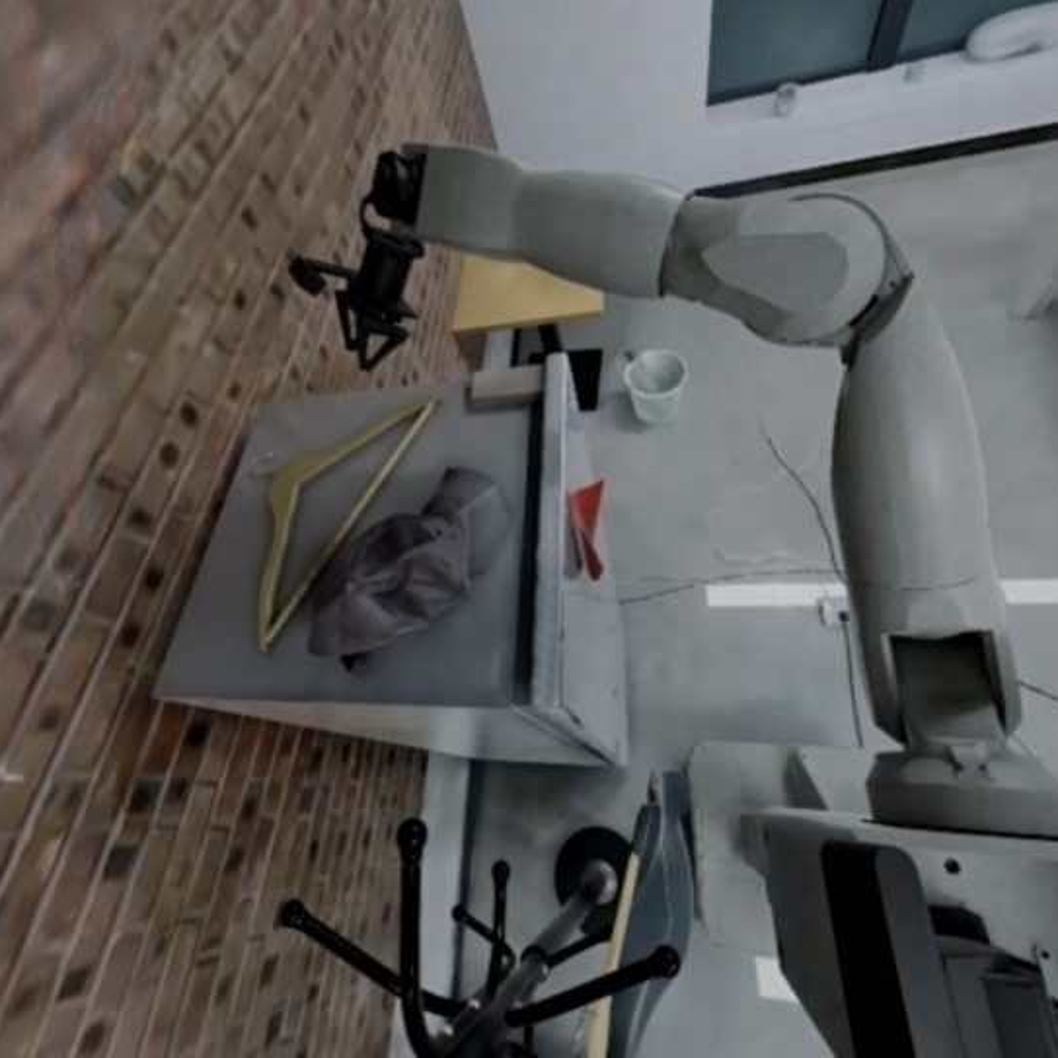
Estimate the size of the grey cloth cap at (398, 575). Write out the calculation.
True size ~ 28.9 cm
Edge pixels: (308, 646), (502, 496)
Apparent size = sqrt((502 - 308)**2 + (646 - 496)**2) = 245 px
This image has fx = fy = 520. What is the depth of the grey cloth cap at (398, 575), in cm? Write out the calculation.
Distance = focal length * true size / apparent size = 520 * 28.9 / 245 = 61.3 cm
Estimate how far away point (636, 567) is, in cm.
216.5
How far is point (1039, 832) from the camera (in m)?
0.402
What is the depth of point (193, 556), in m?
0.850
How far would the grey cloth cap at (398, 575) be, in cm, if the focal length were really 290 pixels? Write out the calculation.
Distance = focal length * true size / apparent size = 290 * 28.9 / 245 = 34.2 cm
